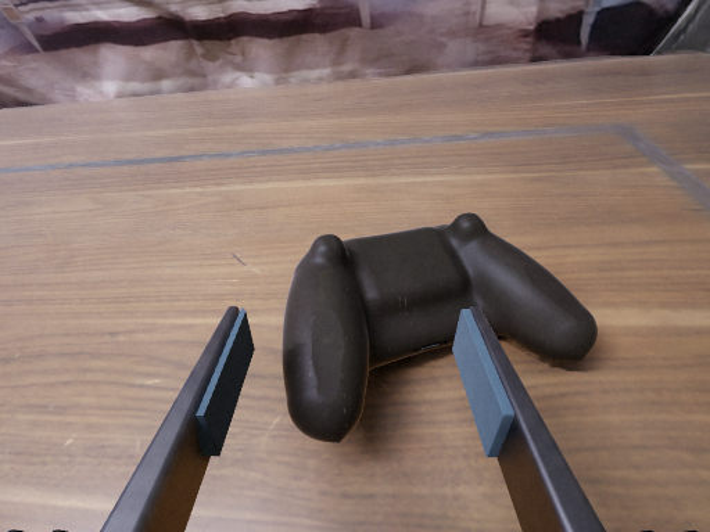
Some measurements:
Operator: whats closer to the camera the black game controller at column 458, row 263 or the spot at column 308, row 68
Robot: black game controller at column 458, row 263
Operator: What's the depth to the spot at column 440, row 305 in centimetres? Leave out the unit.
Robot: 19.1
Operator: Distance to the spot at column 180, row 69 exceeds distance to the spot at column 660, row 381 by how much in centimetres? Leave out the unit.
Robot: 43.6
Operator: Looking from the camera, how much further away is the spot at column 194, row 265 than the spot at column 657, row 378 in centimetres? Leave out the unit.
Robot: 10.2
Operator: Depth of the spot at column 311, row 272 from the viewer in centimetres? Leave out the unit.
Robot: 17.1
